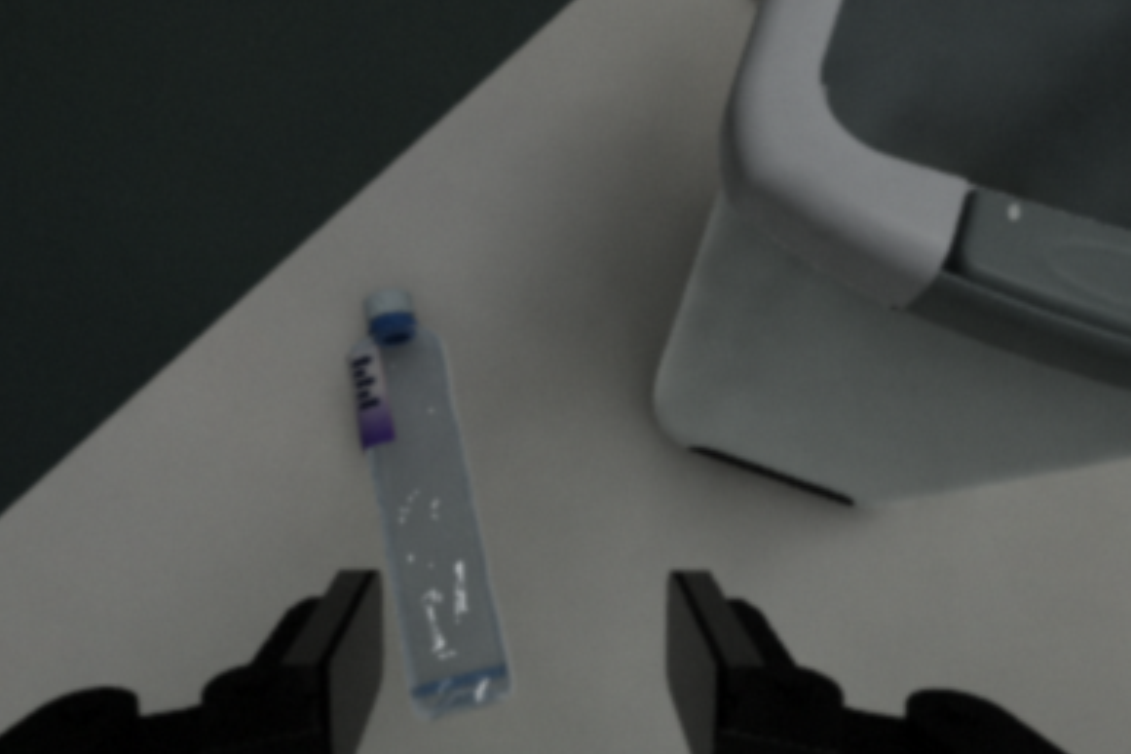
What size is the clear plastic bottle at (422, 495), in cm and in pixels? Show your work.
Physical span ≈ 22.5 cm
Edges: (386, 312), (466, 712)
Span in the image = √((466 - 386)² + (712 - 312)²) = 408 px
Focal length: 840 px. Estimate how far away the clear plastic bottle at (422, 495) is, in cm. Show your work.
Depth = focal length · physical span / span in the image = 840 · 22.5 / 408 = 46.3 cm
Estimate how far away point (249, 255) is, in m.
1.387
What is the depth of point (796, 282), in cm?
23.4
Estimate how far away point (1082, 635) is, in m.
0.474
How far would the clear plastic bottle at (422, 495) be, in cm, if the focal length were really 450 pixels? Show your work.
Depth = focal length · physical span / span in the image = 450 · 22.5 / 408 = 24.8 cm
